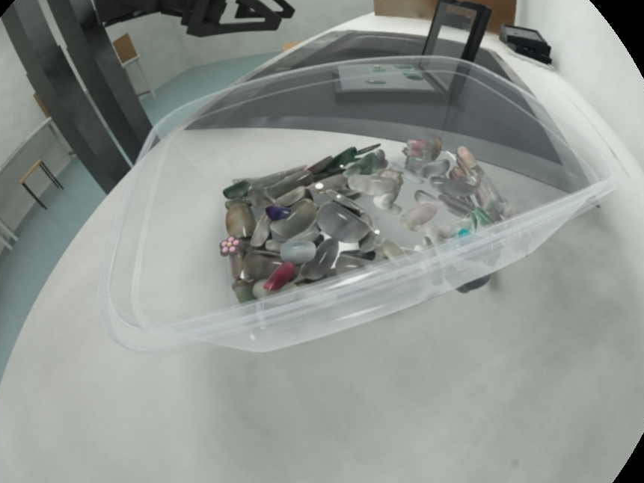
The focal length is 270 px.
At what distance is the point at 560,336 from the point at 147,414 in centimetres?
16.8

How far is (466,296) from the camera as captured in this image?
0.09 metres

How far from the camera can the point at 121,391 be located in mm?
76

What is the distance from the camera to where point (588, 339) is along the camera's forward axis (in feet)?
0.22

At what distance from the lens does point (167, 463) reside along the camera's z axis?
0.194 ft

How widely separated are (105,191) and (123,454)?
52.7cm

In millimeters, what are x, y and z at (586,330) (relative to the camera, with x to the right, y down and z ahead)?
(118, 36, 71)

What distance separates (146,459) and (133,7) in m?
0.40

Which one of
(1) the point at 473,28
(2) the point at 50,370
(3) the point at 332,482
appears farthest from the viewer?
(1) the point at 473,28

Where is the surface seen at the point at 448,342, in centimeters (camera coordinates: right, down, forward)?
(4.5, 3.4, 8.1)

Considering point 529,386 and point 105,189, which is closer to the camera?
point 529,386

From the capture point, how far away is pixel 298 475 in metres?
0.06

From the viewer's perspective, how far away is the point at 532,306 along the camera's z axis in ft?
0.27

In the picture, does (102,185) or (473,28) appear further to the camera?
(102,185)

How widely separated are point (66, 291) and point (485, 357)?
0.22 meters

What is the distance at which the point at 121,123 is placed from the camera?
367 millimetres

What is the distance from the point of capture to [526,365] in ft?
0.23
